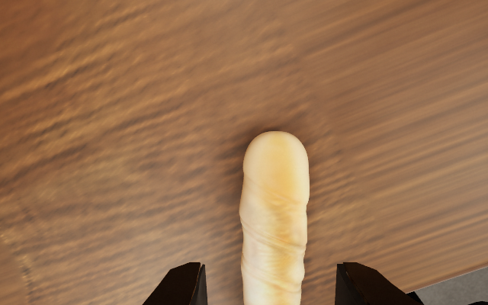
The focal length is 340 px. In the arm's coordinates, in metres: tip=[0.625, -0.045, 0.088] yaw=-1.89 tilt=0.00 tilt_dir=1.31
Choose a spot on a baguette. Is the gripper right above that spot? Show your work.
Baguette: at (274, 282)
Where the gripper would land: (265, 253)
Error right in the image: about 0.004 m
Error up in the image: about -0.016 m
Image right, in the arm's axes = (cos(yaw), sin(yaw)) = (cos(-1.89), sin(-1.89)) = (-0.314, -0.949)
Image up, in the arm's axes = (-sin(yaw), cos(yaw)) = (0.949, -0.314)
Move = error right * image right + error up * image up = 0.004 * (-0.314, -0.949) + (-0.016) * (0.949, -0.314) = (-0.016, 0.001) m
Goal = tip + move = (0.625, -0.045) + (-0.016, 0.001) = (0.609, -0.044) m
Length of the move = sqrt((-0.016)^2 + 0.001^2) = 0.016 m
Lined up (within 0.02 m)? 0.016 < 0.02, so yes
